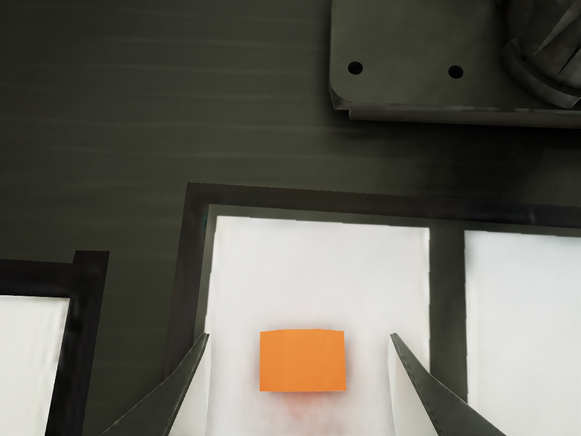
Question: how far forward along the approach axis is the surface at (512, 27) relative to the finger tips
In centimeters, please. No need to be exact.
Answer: Approx. 5 cm.

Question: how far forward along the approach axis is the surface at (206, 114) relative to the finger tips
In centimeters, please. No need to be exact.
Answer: Approx. 7 cm.

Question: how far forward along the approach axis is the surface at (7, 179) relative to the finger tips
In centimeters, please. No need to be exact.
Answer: Approx. 5 cm.

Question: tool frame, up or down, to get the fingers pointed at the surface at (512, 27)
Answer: Up.

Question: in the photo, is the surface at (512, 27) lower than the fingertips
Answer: No.

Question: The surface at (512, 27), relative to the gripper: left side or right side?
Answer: Right.

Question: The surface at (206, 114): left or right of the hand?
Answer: Left.

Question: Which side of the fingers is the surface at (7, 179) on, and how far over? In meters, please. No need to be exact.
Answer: 0.12 m to the left.

